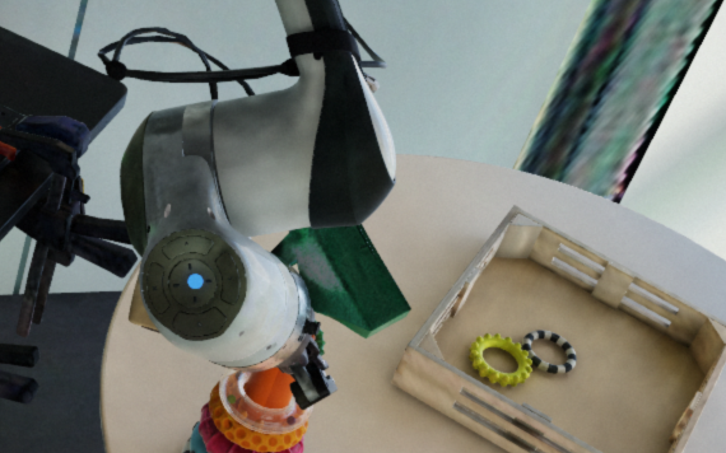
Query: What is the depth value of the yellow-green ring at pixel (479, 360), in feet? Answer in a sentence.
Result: The yellow-green ring at pixel (479, 360) lies at roughly 5.6 ft from the camera.
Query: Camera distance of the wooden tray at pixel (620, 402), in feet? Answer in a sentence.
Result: Looking through the camera, the wooden tray at pixel (620, 402) is about 5.8 ft away.
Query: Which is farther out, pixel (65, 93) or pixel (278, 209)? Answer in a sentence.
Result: Of the two, pixel (65, 93) and pixel (278, 209), the farther is pixel (65, 93).
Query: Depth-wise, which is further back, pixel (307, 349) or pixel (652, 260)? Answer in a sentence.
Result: Of pixel (307, 349) and pixel (652, 260), the one farther from the camera is pixel (652, 260).
